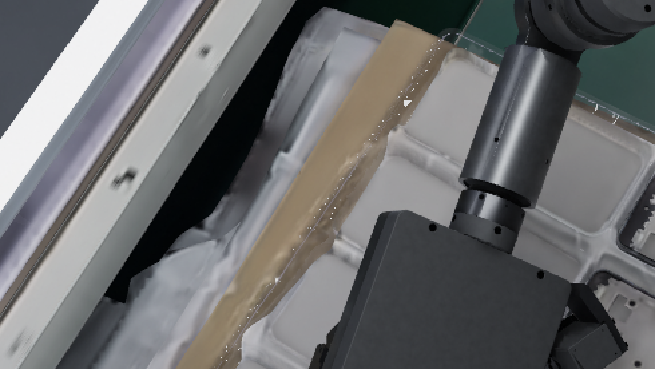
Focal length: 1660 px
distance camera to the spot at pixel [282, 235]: 1.24 meters
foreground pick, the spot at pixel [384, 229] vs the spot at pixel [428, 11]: the spot at pixel [384, 229]
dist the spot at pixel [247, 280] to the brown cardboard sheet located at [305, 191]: 0.08 meters
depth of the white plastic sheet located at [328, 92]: 1.29 meters
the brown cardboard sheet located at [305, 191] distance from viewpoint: 1.26 meters
